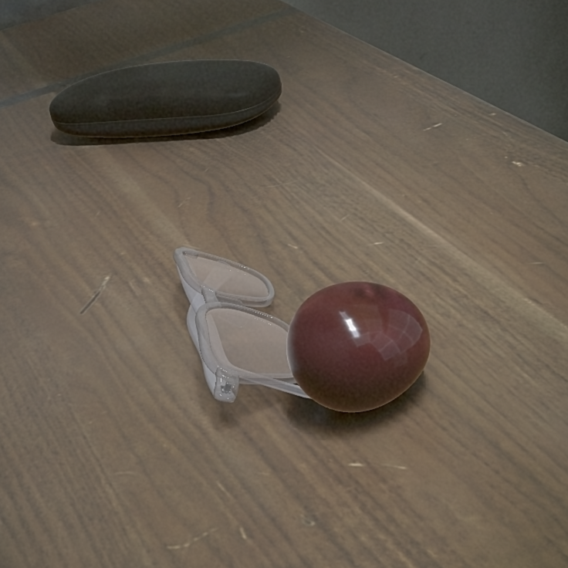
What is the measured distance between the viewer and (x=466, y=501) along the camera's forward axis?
46.9cm

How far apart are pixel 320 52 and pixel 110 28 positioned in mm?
256

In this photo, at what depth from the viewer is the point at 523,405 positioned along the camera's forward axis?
51.4 cm

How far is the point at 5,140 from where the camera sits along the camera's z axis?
0.925m

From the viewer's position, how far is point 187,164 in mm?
813

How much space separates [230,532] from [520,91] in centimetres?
103.9

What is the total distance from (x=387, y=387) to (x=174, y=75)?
407 mm

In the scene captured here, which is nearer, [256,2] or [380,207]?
[380,207]

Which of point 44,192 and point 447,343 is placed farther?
point 44,192

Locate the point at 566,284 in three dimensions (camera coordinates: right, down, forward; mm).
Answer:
(128, 0, 589)

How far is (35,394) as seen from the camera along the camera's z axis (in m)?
0.600

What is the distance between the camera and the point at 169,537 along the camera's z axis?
1.594 ft

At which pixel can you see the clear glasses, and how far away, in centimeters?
(227, 361), 54.4 centimeters

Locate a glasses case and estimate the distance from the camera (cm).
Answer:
(147, 114), 84.9 cm

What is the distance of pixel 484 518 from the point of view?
1.504ft

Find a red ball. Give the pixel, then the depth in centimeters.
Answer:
(336, 362), 50.1 centimeters

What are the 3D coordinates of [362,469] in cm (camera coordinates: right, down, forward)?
(3.0, 7.1, 49.8)

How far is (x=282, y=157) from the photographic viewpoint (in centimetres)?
79.2

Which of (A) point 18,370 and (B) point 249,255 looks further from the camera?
(B) point 249,255

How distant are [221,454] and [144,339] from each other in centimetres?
11.5
